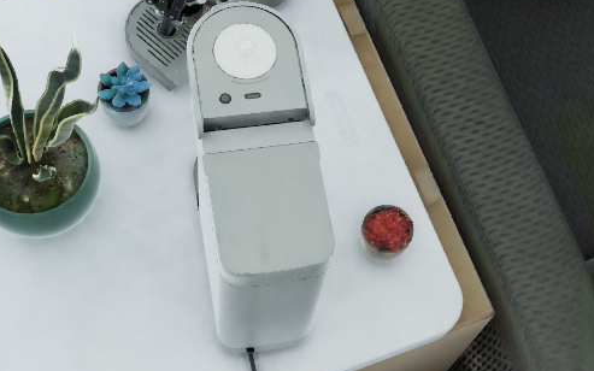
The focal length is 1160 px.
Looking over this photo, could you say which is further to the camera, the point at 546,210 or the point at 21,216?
the point at 546,210

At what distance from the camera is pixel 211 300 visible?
1.356m

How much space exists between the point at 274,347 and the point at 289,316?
0.392ft

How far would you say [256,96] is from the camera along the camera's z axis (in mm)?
1120

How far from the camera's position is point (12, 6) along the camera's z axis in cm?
148.5

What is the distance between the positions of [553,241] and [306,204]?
49.6 cm

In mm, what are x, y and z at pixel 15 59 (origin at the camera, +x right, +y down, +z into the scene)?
(-346, -155, 1457)

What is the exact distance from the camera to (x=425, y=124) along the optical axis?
1.560 m

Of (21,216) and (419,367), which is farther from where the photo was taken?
(419,367)

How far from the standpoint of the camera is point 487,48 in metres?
1.792

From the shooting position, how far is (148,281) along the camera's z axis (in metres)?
1.360

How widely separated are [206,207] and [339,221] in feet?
0.872

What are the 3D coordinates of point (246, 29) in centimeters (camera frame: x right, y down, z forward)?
(-4.9, -15.3, 114.8)

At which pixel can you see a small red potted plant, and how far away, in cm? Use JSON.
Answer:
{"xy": [377, 233], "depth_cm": 133.2}

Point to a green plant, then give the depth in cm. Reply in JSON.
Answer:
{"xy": [28, 153], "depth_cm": 128.1}

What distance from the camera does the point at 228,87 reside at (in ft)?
3.682

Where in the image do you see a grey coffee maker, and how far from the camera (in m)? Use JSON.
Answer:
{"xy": [243, 178], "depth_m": 1.100}

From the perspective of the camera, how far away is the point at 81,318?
1.338 m

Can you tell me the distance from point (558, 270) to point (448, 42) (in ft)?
1.137

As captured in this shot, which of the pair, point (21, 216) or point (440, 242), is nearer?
point (21, 216)
